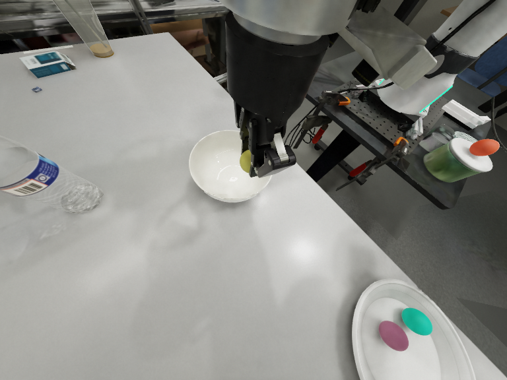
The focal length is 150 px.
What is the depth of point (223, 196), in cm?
33.4
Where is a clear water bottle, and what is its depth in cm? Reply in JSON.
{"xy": [75, 192], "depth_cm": 26.0}
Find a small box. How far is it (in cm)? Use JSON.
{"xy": [49, 63], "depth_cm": 43.0}
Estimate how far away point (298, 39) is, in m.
0.090
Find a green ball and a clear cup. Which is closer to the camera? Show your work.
Green ball: pixel (414, 316), depth ≈ 27.8 cm
Clear cup: pixel (77, 16), depth ≈ 41.4 cm
Comparison: 27.8 < 41.4
Answer: green ball
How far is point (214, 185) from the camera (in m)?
0.350
